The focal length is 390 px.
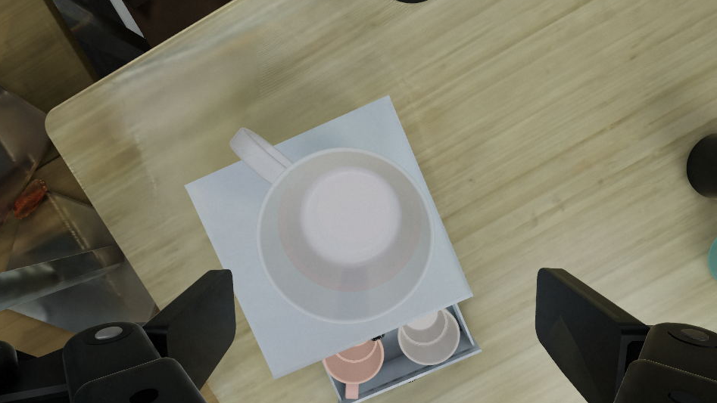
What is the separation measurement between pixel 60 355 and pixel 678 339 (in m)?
0.107

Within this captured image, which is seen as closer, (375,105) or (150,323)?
(150,323)

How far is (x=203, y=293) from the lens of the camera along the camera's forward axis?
9.2 centimetres

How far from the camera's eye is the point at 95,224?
622 millimetres

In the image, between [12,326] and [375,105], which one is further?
[12,326]

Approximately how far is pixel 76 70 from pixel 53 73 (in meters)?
0.035

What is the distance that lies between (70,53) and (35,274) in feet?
1.152

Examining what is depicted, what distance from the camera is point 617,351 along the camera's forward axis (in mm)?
74

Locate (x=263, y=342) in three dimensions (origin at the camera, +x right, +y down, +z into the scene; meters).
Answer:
(-0.072, 0.107, 0.298)

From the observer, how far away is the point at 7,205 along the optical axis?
622mm

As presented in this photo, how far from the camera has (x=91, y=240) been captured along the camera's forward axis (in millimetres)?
624

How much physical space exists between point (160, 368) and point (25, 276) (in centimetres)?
54.3

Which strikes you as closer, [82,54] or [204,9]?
[82,54]

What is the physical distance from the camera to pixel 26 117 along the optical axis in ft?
2.003

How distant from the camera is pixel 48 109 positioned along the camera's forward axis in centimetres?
62.1

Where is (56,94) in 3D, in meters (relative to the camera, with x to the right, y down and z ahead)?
(-0.467, -0.165, 0.619)

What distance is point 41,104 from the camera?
621 millimetres
